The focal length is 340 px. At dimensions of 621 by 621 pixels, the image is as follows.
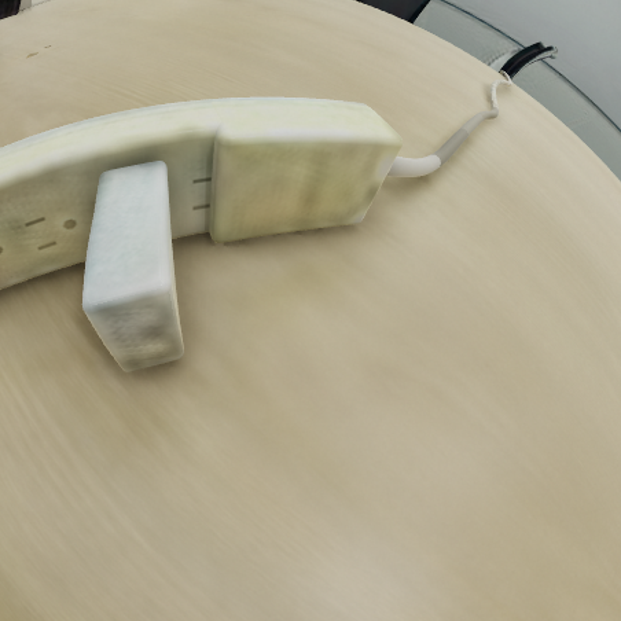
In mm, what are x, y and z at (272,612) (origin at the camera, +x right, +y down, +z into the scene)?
(-8, 88, 72)

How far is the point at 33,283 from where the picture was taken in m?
0.102

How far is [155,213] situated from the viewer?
0.079 metres

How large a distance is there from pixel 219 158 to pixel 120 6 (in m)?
0.594

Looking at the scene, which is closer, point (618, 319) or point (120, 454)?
point (120, 454)

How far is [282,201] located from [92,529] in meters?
0.128

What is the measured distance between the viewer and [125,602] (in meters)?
0.061

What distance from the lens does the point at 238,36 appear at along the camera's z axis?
288mm

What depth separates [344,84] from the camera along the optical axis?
10.20 inches

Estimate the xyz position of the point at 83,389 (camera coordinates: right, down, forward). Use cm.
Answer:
(-7.2, 2.4, 9.0)

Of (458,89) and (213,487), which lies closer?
(213,487)

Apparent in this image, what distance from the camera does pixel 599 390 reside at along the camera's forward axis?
162 mm

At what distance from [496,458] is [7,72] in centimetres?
49.2

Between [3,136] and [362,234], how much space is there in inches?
9.26

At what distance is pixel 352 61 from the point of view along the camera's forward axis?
31.1cm

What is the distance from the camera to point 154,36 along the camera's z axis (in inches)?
10.19

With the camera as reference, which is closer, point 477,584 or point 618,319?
point 477,584
